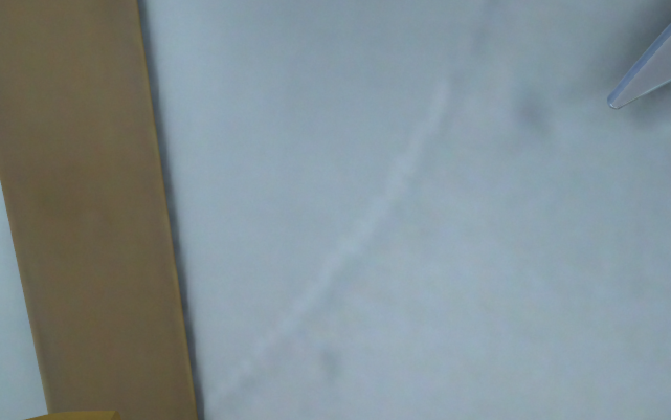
Measured point to point, the surface at 515,140 and the surface at 560,12 are 1.7 cm apart.
The estimated depth of the surface at 335,210 from the camera is 14.6 cm.
The estimated depth of the surface at 515,140 from the camera is 13.8 cm.
The segment joining the surface at 215,316 and the surface at 497,239 has a length of 4.1 cm.
When the surface at 560,12 and the surface at 193,387 are compared by distance to the camera, the closer is the surface at 560,12.
The direct distance between the surface at 335,210 and the surface at 552,356 works out to 3.5 cm.
The surface at 497,239 appears at a camera distance of 14.3 cm.
From the viewpoint of this photo, the surface at 215,316 is 15.5 cm away.
